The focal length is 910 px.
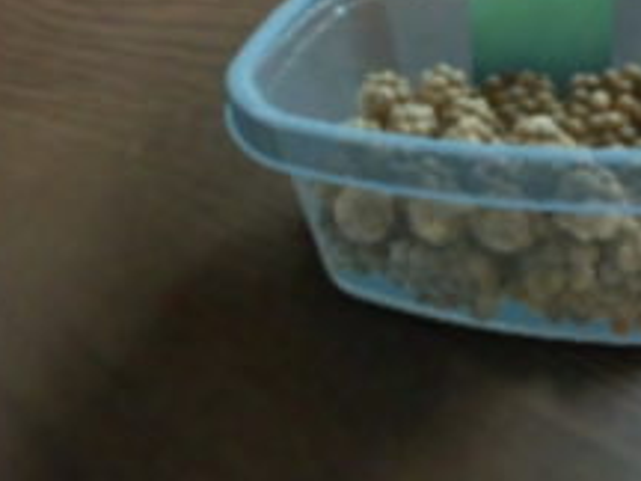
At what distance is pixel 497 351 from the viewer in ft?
0.865

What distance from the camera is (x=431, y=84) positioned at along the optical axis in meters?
0.302

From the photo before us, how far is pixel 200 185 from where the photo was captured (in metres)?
0.359

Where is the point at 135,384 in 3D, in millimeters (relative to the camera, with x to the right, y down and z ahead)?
(-56, 44, 282)

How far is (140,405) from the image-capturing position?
0.275 m

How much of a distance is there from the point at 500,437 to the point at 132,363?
0.118 meters

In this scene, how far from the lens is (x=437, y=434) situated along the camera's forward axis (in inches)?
9.66

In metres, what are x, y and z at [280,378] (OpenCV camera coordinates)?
(-0.011, 0.041, 0.272)

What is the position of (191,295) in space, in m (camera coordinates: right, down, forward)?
(-0.043, 0.018, 0.309)

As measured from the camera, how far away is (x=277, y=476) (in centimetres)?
24.6

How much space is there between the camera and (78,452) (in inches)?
10.47

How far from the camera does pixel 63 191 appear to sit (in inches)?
14.72

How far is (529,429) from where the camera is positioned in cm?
24.1
